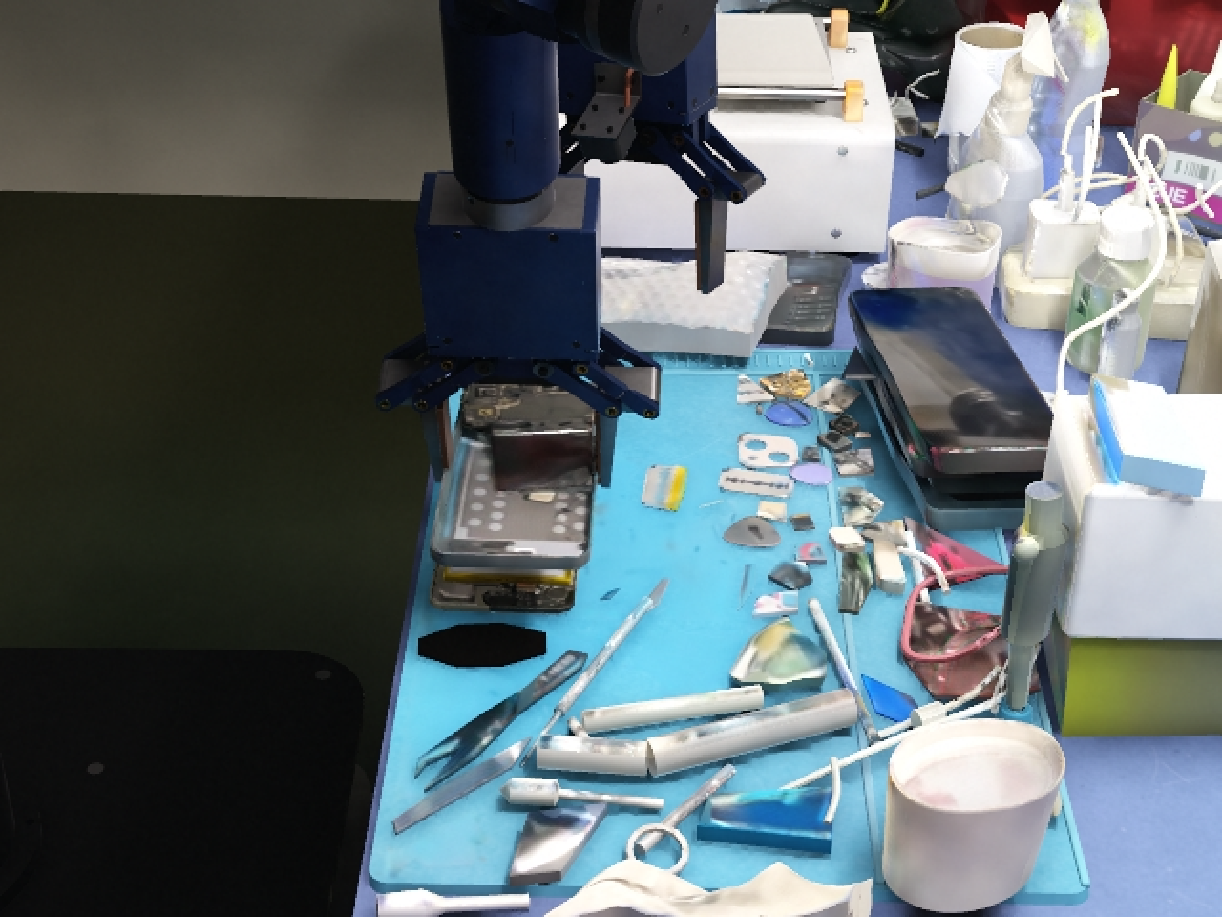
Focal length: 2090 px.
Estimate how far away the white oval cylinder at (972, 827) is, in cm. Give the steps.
Real size ~ 8.3 cm
Edges: (966, 911), (980, 718)
Size in the image = sqrt((980 - 966)**2 + (911 - 718)**2) = 194 px
Distance = focal length * real size / size in the image = 2090 * 8.3 / 194 = 89.4 cm
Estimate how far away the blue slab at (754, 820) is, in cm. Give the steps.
Real size ~ 5.5 cm
Edges: (698, 820), (822, 820)
Size in the image = 822 - 698 = 124 px
Distance = focal length * real size / size in the image = 2090 * 5.5 / 124 = 92.7 cm
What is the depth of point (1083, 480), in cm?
92.9
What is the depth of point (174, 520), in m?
2.486
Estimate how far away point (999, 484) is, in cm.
112.0
